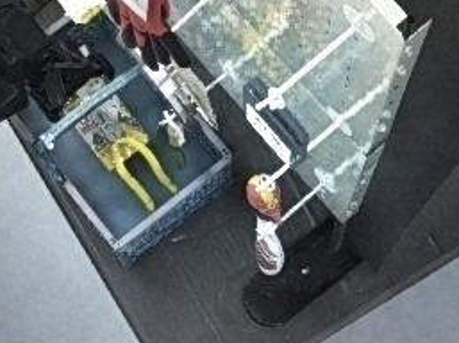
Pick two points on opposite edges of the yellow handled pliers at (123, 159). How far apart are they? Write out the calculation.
Actual size ≈ 7.0 cm
Opposite edges: (109, 171), (149, 140)
Apparent size = sqrt((149 - 109)^2 + (171 - 140)^2) = 51 px
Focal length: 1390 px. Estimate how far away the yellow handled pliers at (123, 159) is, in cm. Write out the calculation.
Depth = focal length * actual size / apparent size = 1390 * 7.0 / 51 = 190.8 cm
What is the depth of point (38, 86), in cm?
182.0
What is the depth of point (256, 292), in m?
1.948
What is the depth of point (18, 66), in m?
1.709
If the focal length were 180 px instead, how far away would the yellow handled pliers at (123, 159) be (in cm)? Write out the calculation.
Depth = focal length * actual size / apparent size = 180 * 7.0 / 51 = 24.7 cm
